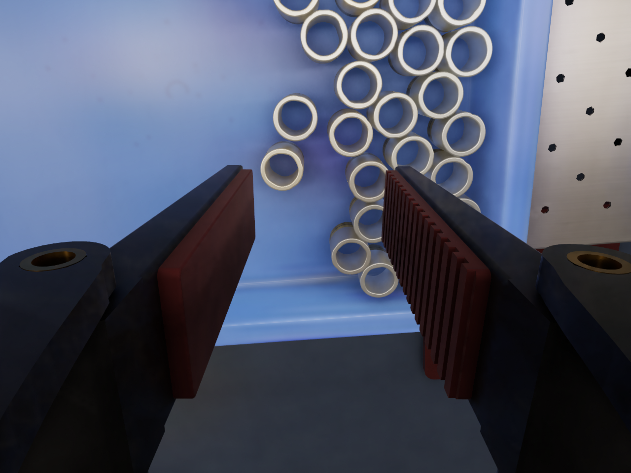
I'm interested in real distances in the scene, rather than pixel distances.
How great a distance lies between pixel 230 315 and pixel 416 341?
982 mm

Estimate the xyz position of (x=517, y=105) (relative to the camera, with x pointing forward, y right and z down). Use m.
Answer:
(0.213, 0.103, -0.066)

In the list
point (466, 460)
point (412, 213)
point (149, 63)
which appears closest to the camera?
point (412, 213)

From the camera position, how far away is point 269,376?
46.99 inches

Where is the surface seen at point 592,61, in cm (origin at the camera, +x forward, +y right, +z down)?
(24.0, 15.8, -10.0)

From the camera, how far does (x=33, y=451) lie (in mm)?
46

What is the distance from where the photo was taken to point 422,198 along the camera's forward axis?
0.296 ft

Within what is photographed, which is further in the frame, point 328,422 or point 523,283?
point 328,422

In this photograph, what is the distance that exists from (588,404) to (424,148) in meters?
0.201

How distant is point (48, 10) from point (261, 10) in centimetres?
11.4

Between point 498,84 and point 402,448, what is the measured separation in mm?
1310

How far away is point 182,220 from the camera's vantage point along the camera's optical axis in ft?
0.236

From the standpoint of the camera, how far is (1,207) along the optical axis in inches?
10.41

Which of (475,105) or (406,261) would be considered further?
(475,105)

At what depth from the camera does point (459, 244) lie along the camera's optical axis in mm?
65

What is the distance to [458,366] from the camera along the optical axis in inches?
2.41

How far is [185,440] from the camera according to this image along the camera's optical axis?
1.273m

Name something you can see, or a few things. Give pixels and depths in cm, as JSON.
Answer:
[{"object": "sleeve", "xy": [430, 36], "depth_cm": 21.0}]
